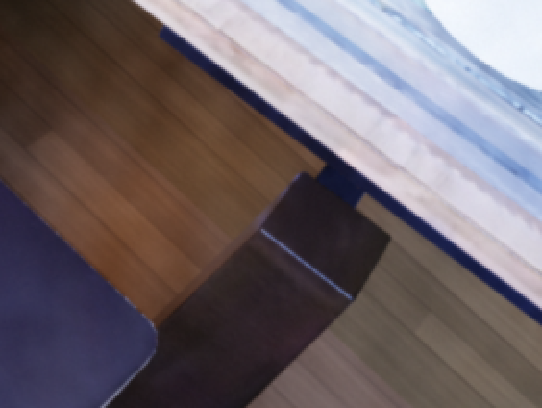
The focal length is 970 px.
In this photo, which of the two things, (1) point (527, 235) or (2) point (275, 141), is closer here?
(1) point (527, 235)

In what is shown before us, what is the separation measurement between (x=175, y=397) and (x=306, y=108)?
37.4cm

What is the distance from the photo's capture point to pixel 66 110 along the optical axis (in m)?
1.365

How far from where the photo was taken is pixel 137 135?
4.572 feet

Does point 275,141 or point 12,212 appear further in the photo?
point 275,141

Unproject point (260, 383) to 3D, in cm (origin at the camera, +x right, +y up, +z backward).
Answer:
(-0.8, -13.6, -74.2)

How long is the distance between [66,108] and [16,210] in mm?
916

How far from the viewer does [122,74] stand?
4.743 feet

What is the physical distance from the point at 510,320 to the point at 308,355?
1.184 ft

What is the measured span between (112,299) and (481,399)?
1.016 m

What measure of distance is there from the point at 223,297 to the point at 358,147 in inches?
8.65

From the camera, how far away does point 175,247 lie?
1.316 meters

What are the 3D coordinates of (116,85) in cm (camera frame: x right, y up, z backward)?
(-23.1, 17.6, -142.9)

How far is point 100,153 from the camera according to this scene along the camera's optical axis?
4.428ft

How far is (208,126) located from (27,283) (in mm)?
1015

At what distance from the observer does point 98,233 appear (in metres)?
1.276

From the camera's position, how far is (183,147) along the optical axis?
141.7cm

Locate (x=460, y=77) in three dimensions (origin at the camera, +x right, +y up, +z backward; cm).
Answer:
(9.6, 6.4, -49.9)

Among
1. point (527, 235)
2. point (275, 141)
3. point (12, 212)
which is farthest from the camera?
point (275, 141)

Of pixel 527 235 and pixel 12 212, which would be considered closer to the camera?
pixel 12 212

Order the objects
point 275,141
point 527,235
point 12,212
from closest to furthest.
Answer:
point 12,212
point 527,235
point 275,141

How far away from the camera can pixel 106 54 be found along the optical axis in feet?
4.771

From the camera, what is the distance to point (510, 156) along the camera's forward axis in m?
0.505
